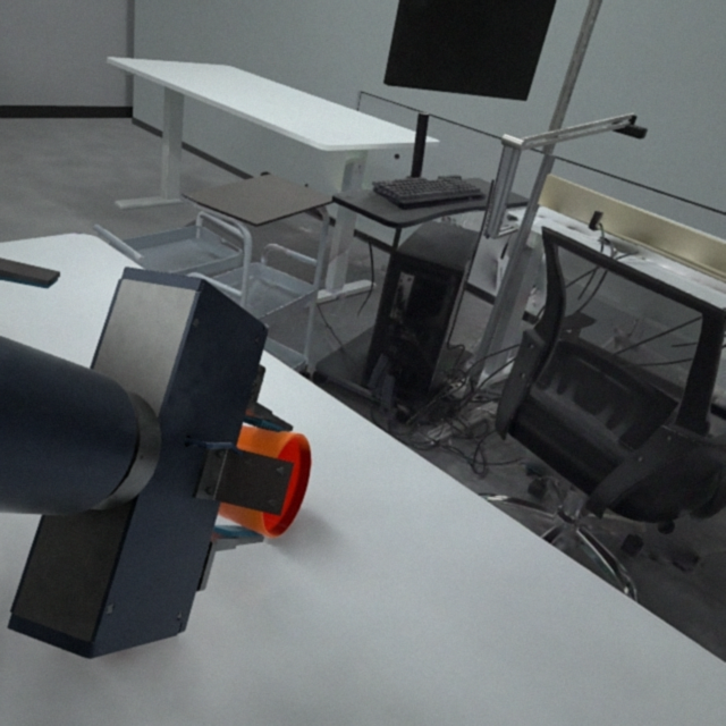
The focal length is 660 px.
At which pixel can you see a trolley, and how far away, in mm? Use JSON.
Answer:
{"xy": [271, 305], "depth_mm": 2009}

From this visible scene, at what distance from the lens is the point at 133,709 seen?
49.9cm

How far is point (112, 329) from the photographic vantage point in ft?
0.961

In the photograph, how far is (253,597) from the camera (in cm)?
60.8

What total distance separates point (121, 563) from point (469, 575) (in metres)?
0.483

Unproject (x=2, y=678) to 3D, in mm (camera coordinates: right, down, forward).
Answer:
(-273, 239, 501)

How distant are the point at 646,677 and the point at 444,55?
1.603 meters

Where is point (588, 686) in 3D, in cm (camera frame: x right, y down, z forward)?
(20.2, 29.1, 59.3)

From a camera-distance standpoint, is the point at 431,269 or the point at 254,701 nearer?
the point at 254,701

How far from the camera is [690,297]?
3.672 feet

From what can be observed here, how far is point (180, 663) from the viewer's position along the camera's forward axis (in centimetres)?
53.9

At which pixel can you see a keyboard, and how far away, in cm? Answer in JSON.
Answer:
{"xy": [394, 193], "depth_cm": 175.6}

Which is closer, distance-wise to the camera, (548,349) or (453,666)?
(453,666)

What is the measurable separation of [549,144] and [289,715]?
160.2 centimetres

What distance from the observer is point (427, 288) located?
197.9 cm

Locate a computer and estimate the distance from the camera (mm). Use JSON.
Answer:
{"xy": [435, 273], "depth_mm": 1959}

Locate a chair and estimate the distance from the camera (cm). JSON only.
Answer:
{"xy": [649, 436], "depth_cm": 135.0}

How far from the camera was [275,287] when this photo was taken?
212.5 centimetres

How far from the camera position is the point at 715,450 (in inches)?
58.94

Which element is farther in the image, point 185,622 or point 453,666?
point 453,666

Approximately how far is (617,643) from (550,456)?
0.862 m
